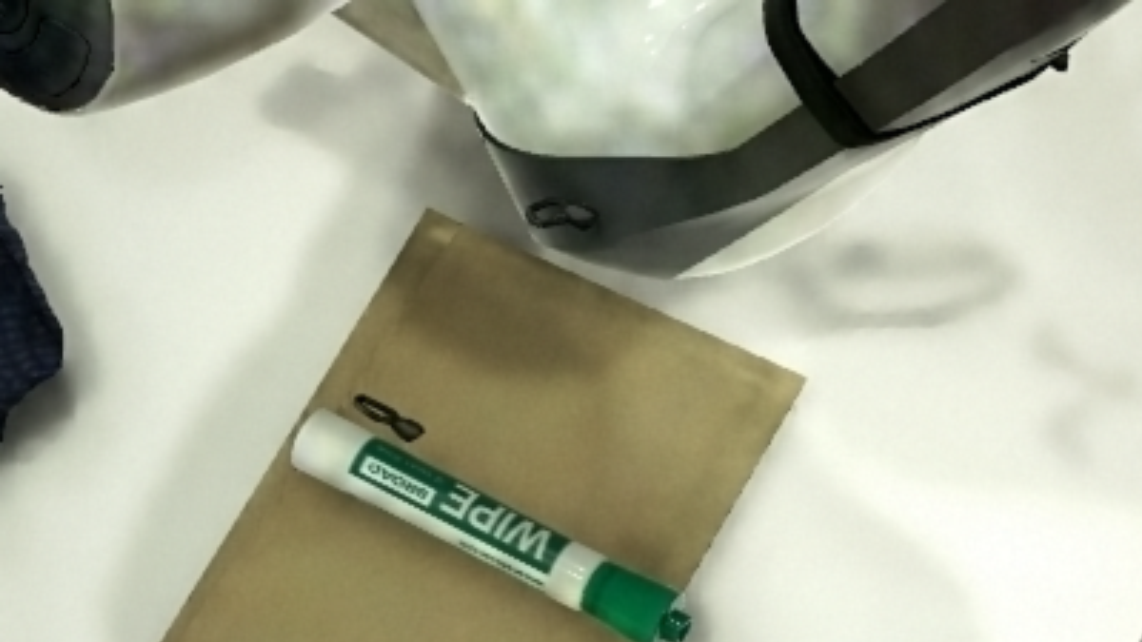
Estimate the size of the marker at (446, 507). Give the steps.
Physical size ~ 9.1 cm
Edge pixels: (300, 432), (587, 581)
Size in pixels = sqrt((587 - 300)**2 + (581 - 432)**2) = 323 px
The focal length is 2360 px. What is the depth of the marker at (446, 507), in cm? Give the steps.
Distance = focal length * physical size / size in pixels = 2360 * 9.1 / 323 = 66.5 cm
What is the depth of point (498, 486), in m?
0.657
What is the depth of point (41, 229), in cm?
70.1
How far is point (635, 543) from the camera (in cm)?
64.9
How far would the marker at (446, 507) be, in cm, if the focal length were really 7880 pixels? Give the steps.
Distance = focal length * physical size / size in pixels = 7880 * 9.1 / 323 = 222.0 cm
